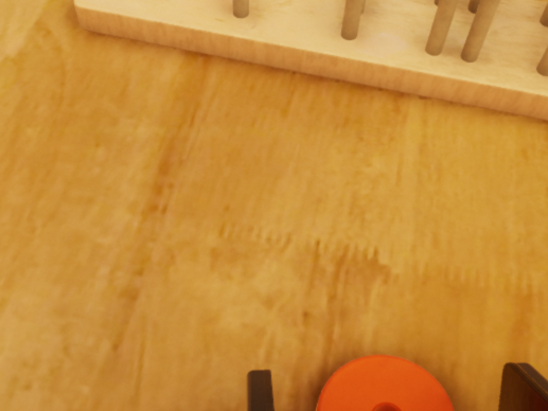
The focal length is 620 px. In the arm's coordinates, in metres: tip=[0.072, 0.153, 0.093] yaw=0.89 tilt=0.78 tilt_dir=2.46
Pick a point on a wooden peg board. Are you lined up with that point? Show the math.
Wooden peg board: pixel (336, 18)
Spot straight below the gripper: (376, 398)
Error right in the image ≈ -0.001 m
Error up in the image ≈ 0.147 m
Image right, in the arm's axes = (cos(yaw), sin(yaw)) = (cos(0.89), sin(0.89)) = (0.629, 0.777)
Image up, in the arm's axes = (-sin(yaw), cos(yaw)) = (-0.777, 0.629)
Move = error right × image right + error up × image up = -0.001 × (0.629, 0.777) + 0.147 × (-0.777, 0.629) = (-0.115, 0.092) m
New position = tip + move = (0.072, 0.153) + (-0.115, 0.092) = (-0.043, 0.245) m
Length of the move = √((-0.115)² + 0.092²) = 0.147 m
Lined up (within 0.02 m)? 0.147 ≥ 0.02, so no
